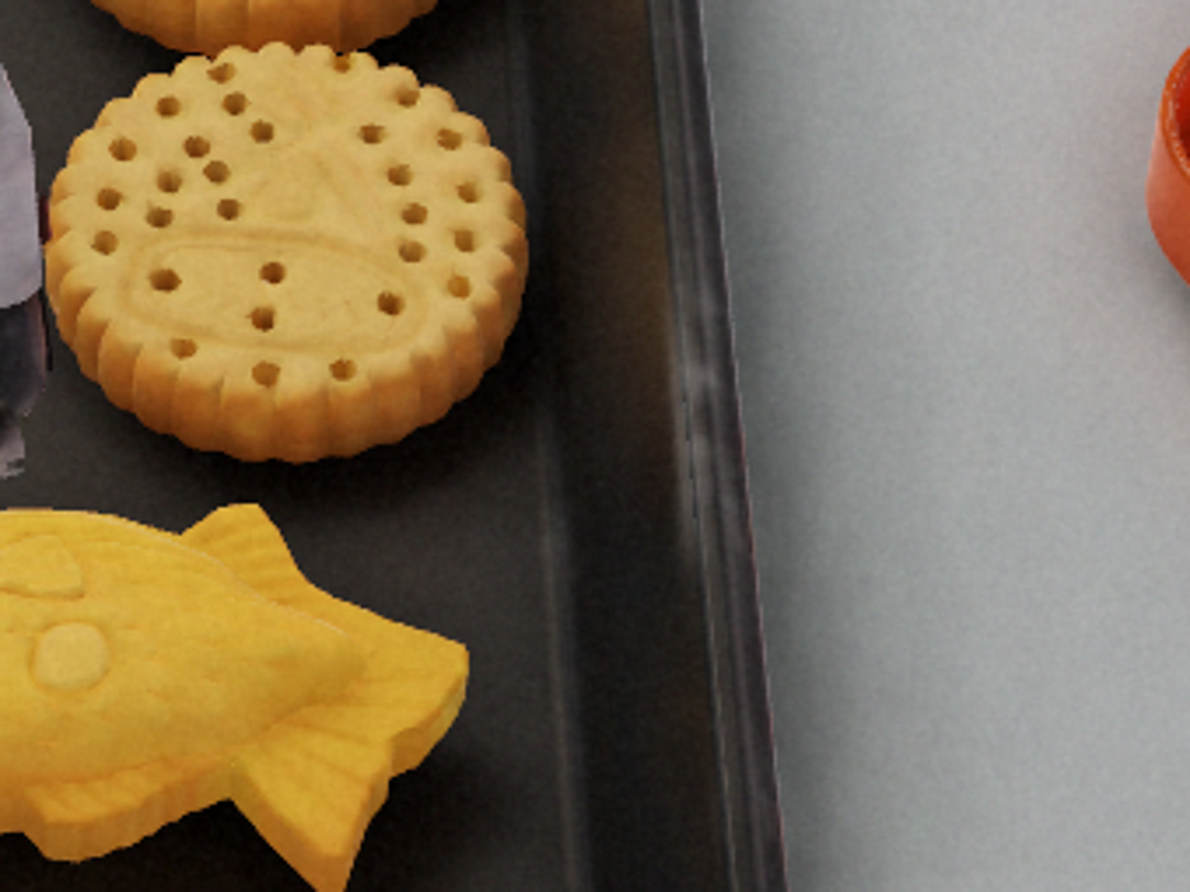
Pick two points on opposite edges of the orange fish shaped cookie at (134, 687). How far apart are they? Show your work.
Actual span ≈ 3.2 cm
Edge pixels: (115, 849), (153, 528)
Span in the image = √((153 − 115)² + (849 − 528)²) = 323 px
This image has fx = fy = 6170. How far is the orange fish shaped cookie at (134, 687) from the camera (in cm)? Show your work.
Depth = focal length × actual span ÷ span in the image = 6170 × 3.2 ÷ 323 = 61.1 cm
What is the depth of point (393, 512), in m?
0.612
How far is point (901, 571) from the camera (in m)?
0.611
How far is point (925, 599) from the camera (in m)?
0.609
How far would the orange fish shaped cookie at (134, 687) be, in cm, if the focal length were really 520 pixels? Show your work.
Depth = focal length × actual span ÷ span in the image = 520 × 3.2 ÷ 323 = 5.2 cm
